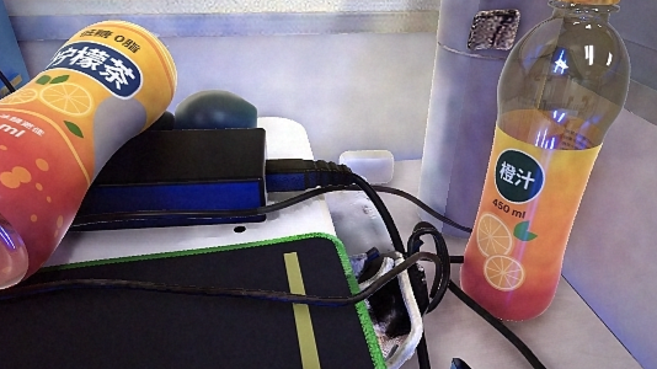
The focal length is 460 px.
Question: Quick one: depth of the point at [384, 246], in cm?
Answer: 34.5 cm

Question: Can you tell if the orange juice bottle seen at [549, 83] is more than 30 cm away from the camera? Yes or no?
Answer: no

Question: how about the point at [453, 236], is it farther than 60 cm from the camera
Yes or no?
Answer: no

